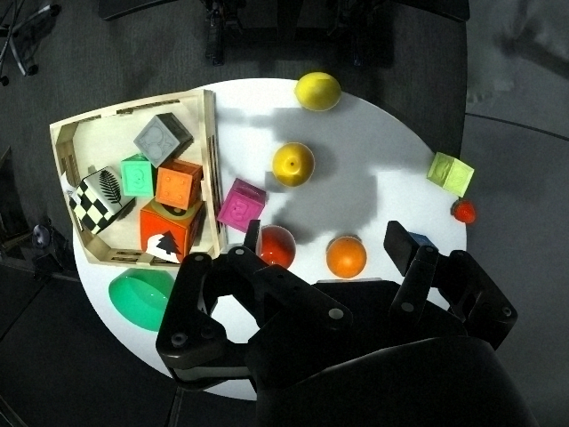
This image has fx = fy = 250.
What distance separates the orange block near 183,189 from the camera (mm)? 327 millimetres
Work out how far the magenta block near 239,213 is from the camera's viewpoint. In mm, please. 347 millimetres
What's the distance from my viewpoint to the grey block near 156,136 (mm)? 290 millimetres
